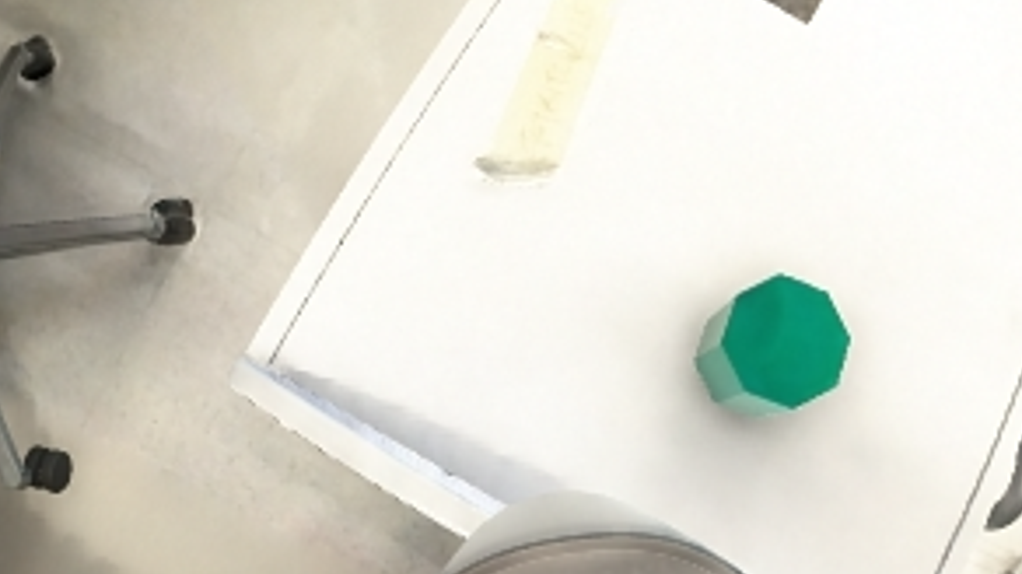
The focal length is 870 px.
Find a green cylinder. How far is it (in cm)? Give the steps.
Position in the image: (768, 351)
Edge pixels: (742, 290), (800, 405)
Size in the image = sqrt((800 - 742)^2 + (405 - 290)^2) = 129 px
Real size: about 3.8 cm
Distance from the camera = focal length * real size / size in the image = 870 * 3.8 / 129 = 25.6 cm
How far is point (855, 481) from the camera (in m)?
0.281
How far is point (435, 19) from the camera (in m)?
1.177
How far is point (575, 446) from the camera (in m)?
0.281
